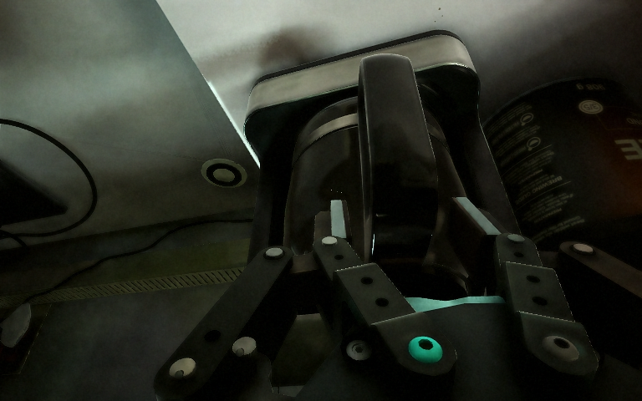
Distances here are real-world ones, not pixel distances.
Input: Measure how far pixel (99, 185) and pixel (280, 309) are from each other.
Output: 68.6 centimetres
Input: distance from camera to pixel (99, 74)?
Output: 48.5 centimetres
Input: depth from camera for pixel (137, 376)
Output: 61.8 centimetres
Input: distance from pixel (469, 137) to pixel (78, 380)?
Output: 75.1 centimetres
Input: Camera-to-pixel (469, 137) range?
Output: 29.8 centimetres
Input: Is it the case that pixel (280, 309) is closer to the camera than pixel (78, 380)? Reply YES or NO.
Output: YES
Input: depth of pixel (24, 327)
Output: 67.3 centimetres
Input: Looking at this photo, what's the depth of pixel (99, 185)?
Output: 67.4 centimetres
